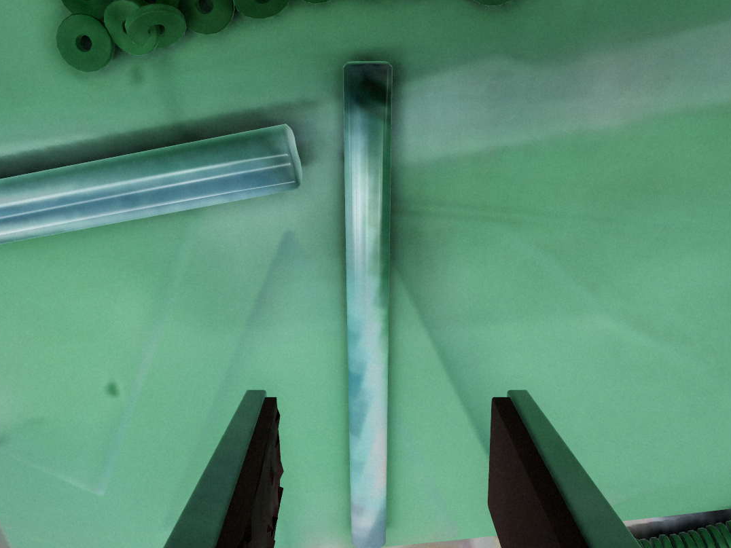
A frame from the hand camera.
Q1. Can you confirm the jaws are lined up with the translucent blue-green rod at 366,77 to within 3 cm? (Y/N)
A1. N

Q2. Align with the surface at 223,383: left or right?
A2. left

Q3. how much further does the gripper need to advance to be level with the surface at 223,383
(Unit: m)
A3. 0.036 m

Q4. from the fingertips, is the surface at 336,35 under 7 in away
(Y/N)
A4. Y

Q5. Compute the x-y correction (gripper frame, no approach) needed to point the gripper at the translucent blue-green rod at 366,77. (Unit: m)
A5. left by 0.004 m, then up by 0.065 m

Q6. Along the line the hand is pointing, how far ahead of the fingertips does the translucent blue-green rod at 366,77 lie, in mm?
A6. 13 mm

